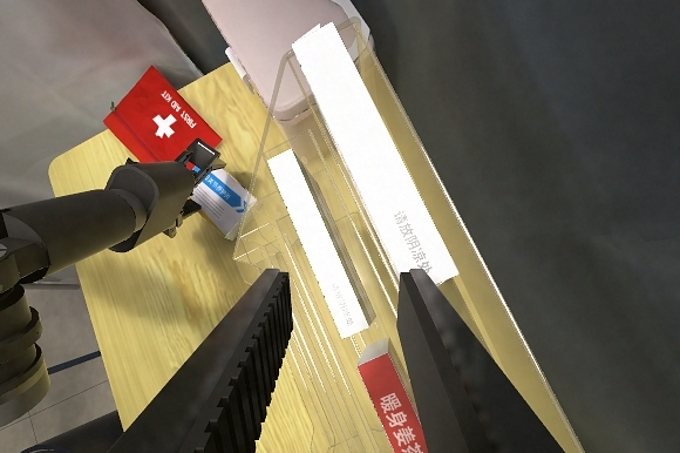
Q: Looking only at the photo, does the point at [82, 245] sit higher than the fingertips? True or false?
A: true
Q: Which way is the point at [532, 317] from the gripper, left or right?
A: right
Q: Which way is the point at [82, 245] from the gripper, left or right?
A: left
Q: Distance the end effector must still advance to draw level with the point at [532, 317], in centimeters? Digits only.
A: 20.0
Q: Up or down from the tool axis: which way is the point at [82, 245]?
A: down
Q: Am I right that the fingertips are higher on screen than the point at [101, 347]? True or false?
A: true
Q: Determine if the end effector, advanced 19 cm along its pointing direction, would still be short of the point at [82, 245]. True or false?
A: false
